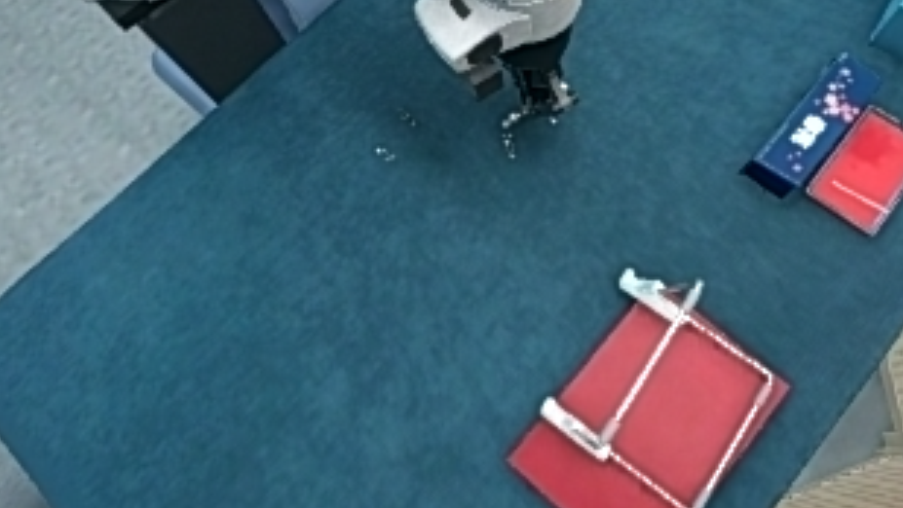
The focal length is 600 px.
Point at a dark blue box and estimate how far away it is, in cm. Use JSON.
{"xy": [819, 106], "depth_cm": 61.8}
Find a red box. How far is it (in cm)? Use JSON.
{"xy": [866, 197], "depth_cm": 61.1}
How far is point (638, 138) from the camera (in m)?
0.66
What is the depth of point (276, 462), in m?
0.58
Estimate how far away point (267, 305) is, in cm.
62.3
